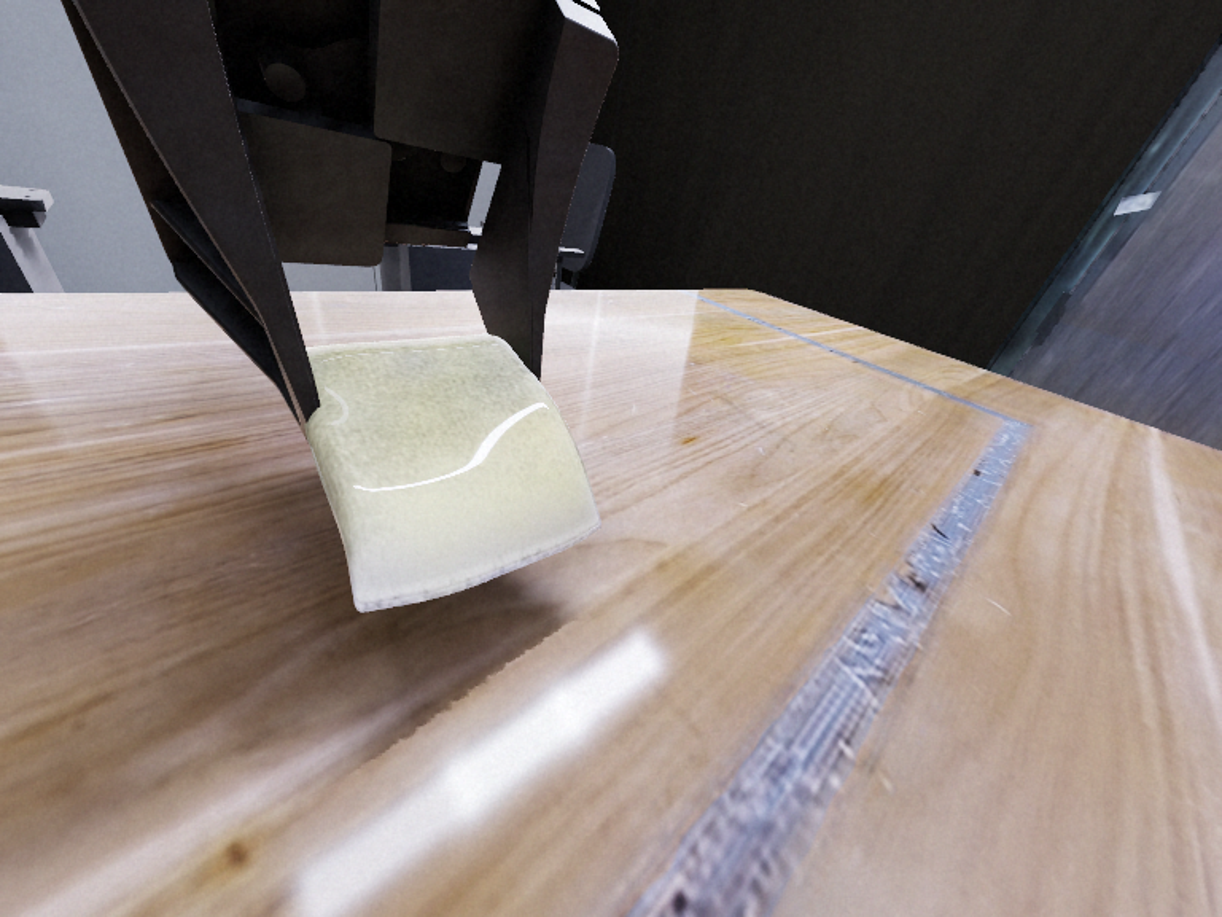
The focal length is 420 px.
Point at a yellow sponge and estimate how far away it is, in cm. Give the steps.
Location: (425, 416)
Opposite edges: (323, 487), (563, 418)
Size in the image = sqrt((563 - 323)^2 + (487 - 418)^2) = 250 px
Actual size ≈ 7.0 cm
Distance from the camera = focal length * actual size / size in the image = 420 * 7.0 / 250 = 11.8 cm
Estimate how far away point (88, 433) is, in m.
0.180
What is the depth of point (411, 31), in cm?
10.9
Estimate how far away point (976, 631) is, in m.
0.176
